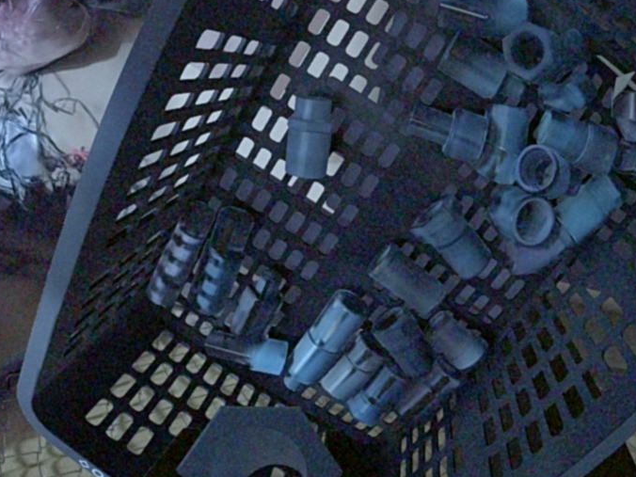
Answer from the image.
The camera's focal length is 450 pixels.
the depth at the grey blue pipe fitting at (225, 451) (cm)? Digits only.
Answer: 8.5
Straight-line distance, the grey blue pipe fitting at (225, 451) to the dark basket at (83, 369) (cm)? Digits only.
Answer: 28.5
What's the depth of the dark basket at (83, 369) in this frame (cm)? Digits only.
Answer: 30.9
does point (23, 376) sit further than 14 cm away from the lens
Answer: yes
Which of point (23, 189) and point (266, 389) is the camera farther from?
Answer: point (23, 189)
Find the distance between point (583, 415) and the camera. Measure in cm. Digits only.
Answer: 21.4
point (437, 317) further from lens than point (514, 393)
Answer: yes
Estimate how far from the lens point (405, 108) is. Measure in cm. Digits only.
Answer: 31.4
